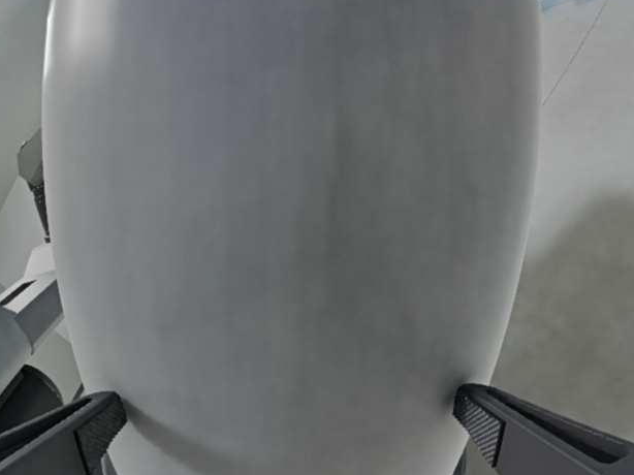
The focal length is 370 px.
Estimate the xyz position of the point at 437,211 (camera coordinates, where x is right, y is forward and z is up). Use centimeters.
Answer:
(2.3, 6.7, 0.5)

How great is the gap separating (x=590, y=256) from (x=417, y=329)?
276 mm

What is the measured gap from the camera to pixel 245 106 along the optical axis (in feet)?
0.18

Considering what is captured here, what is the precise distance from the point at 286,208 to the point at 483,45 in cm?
4.9

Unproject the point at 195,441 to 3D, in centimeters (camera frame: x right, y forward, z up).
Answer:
(-3.0, 8.1, -5.2)

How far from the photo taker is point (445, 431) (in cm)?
9.9

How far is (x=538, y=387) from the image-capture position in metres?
0.23

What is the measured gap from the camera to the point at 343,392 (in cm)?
7.5

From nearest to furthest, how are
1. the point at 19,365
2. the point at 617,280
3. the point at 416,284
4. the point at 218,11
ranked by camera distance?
the point at 218,11 → the point at 416,284 → the point at 617,280 → the point at 19,365

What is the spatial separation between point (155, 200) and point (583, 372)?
279 millimetres

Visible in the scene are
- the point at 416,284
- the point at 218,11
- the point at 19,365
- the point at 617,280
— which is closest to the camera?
the point at 218,11

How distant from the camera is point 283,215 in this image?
6.1cm

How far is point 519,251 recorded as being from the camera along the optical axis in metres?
0.09

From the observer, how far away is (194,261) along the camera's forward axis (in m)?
0.06

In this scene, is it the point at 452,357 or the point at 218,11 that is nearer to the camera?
the point at 218,11

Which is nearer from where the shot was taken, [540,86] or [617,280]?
[540,86]

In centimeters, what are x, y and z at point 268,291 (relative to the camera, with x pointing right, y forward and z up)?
(-0.9, 6.5, -1.0)

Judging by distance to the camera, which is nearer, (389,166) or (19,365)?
(389,166)

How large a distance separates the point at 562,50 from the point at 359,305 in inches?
25.25

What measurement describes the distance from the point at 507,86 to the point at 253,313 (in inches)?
2.73

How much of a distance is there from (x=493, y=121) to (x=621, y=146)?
0.35 metres

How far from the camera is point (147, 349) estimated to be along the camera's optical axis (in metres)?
0.07

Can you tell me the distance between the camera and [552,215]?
318mm
